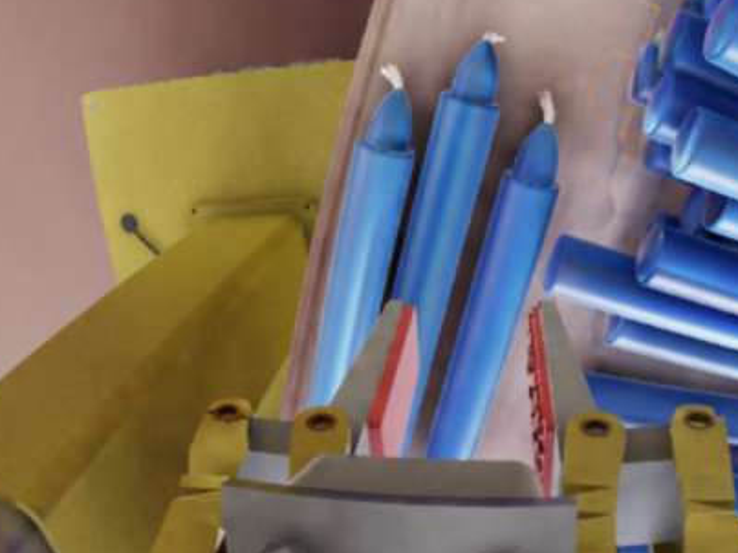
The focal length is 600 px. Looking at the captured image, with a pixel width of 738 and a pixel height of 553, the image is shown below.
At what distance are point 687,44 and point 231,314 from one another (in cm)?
46.7

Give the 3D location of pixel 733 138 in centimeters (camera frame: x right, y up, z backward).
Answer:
(10.5, 3.8, -14.9)

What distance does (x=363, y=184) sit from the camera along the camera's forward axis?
22.5cm

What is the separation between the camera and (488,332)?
0.239 m

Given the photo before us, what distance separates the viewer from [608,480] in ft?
0.294

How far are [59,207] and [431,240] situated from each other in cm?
119.7

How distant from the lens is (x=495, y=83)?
0.678ft

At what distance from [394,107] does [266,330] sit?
44.8 centimetres

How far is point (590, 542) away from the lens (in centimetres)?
7.8

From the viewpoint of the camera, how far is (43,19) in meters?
1.039

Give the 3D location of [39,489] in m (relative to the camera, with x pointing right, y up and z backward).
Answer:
(-0.193, -0.126, -0.304)

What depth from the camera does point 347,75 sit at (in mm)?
677

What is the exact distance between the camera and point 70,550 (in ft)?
1.021
